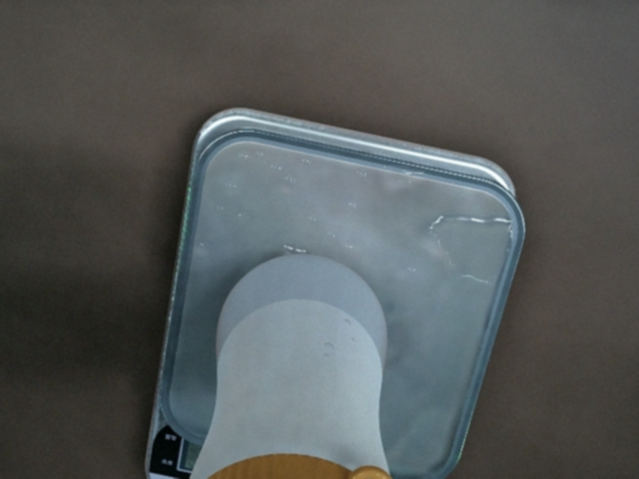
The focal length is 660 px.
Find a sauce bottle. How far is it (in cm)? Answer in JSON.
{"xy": [323, 362], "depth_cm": 19.2}
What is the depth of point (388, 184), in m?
0.273
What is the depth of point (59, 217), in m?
0.322
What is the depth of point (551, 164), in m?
0.303
